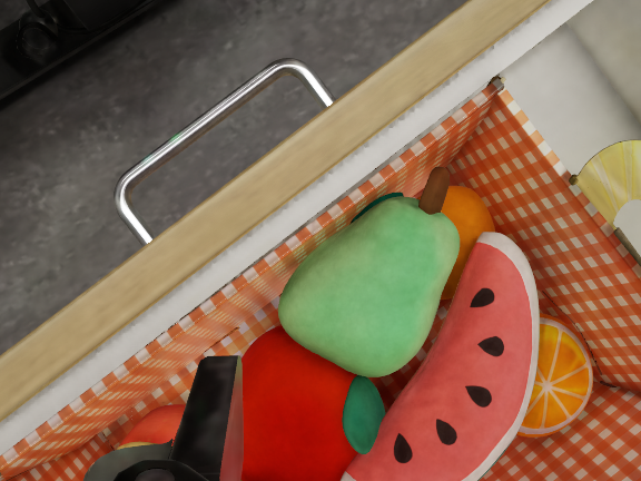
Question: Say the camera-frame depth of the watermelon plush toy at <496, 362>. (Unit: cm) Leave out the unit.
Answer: 38.5

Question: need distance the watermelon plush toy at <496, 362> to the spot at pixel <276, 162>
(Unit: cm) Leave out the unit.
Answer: 13.5

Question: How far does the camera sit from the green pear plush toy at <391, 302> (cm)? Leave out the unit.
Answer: 36.2

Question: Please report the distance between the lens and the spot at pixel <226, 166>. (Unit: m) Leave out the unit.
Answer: 1.162

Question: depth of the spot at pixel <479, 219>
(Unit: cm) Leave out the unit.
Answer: 41.4

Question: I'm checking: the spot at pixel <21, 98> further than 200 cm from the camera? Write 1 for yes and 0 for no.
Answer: 0

